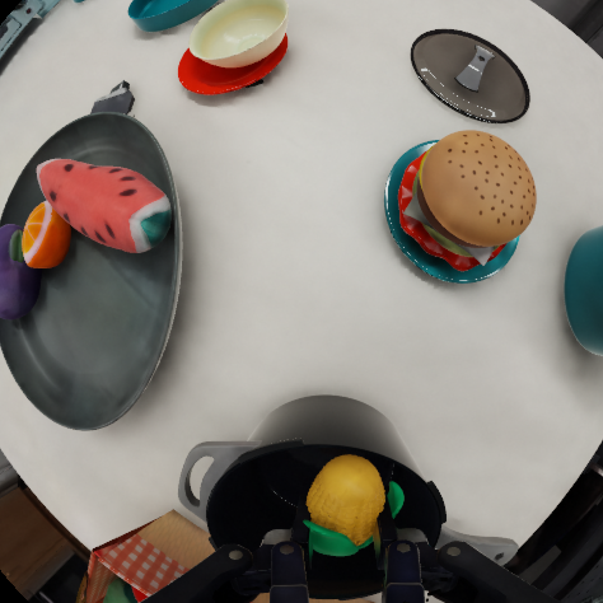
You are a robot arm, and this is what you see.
Query: What lateral offset do the fingertips have to make up to be aligned with the white bowl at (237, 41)? (Unit: millimetres) Leave out the unit. Count right as positive.
Result: -89
Query: How big is the sideways gap from the hand to the lid at (489, 80), and which way? (Unit: millimetres) Leave out the unit. Count right as positive.
Result: +120
Query: What is the lateral distance, with direction, from the gripper tips to the halved orange at (38, 251)? (Unit: millimetres) Leave out the unit. Positive means right.
Result: -225
Query: In the wrist cam, what up/down offset separates the end effector's pointing axis from the lid at (489, 80)? (Unit: millimetres) Leave out the unit. Positive means down.
Result: -284
Query: how far forward must the claw go to be level with the lid at (489, 80)
(Unit: millimetres) Leave out the unit.
Result: 50
Query: Is the halved orange at (38, 251) beyond where the jaws end up after a 30 mm advance along their pointing direction?
Result: no
Query: how far till the fingertips are even with the white bowl
(Unit: millimetres) Leave out the unit.
Result: 52
